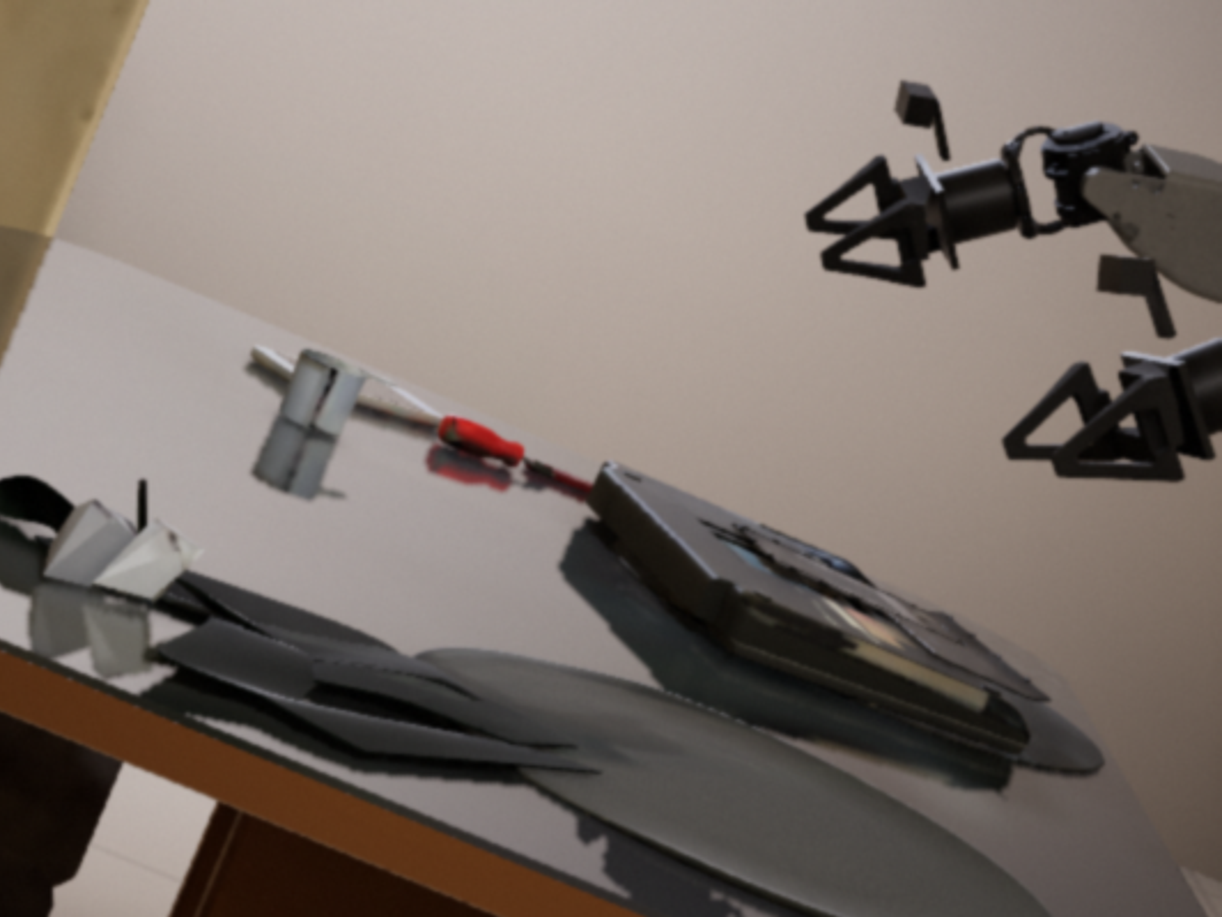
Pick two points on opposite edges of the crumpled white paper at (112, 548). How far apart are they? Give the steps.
True size ≈ 6.9 cm
Edge pixels: (57, 534), (186, 568)
Apparent size = √((186 - 57)² + (568 - 534)²) = 133 px
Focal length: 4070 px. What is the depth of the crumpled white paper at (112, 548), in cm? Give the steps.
Depth = focal length × true size / apparent size = 4070 × 6.9 / 133 = 211.2 cm
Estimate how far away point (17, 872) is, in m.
2.58
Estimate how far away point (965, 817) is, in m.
2.45
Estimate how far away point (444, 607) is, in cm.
241.2
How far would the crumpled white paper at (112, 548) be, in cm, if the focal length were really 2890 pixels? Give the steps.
Depth = focal length × true size / apparent size = 2890 × 6.9 / 133 = 149.9 cm
